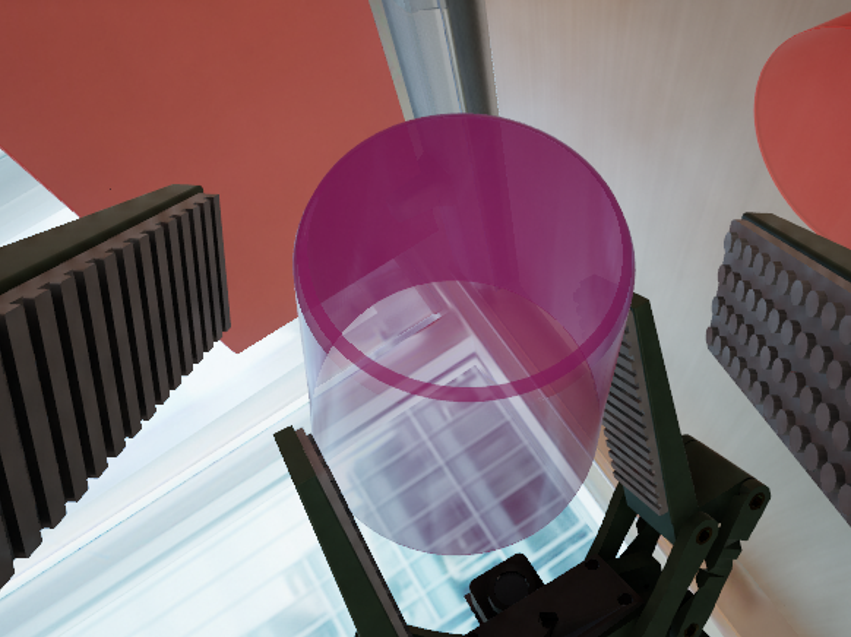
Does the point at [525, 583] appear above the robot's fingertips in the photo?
No.
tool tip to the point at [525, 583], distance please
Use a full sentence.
The separation between the fingertips and the point at [525, 583] measures 16.0 cm.
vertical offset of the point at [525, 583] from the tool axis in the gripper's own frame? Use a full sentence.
For the arm to point straight at the point at [525, 583], its up/down shift in gripper coordinates is 13.9 cm down.
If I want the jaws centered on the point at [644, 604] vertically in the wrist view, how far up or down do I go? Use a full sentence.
The up/down offset of the point at [644, 604] from the tool axis, in the gripper frame, is 12.1 cm down.
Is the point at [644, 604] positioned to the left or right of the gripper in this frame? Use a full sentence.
Aligning the TCP with the point at [644, 604] requires a shift to the right.
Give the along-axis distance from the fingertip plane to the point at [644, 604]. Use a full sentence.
For the fingertips to be even with the point at [644, 604], the arm must advance 4.7 cm.
